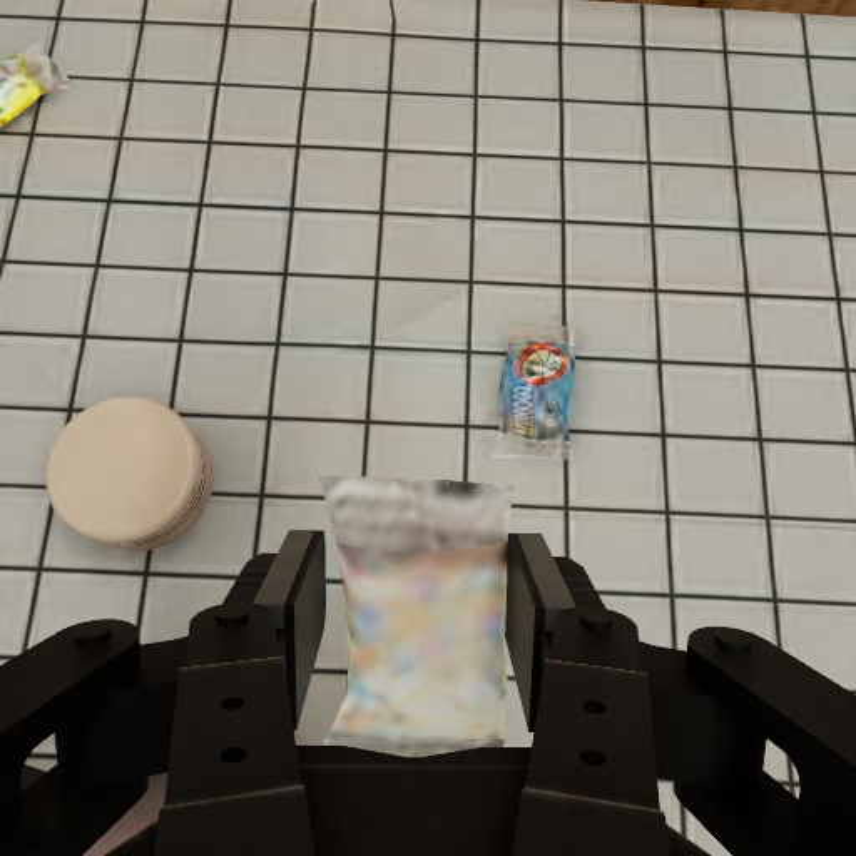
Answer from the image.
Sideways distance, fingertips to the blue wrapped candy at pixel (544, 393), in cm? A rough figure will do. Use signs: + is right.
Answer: +6
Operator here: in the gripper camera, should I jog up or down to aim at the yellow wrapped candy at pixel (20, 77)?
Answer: up
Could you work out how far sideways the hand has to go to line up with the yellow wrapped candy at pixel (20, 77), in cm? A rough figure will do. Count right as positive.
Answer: -21
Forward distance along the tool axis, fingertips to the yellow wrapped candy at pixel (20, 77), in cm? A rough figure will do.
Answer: 31
